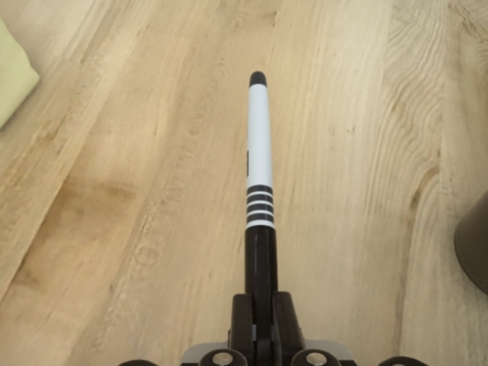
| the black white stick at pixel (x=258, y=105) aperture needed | 1 cm |
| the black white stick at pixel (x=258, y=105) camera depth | 19 cm |
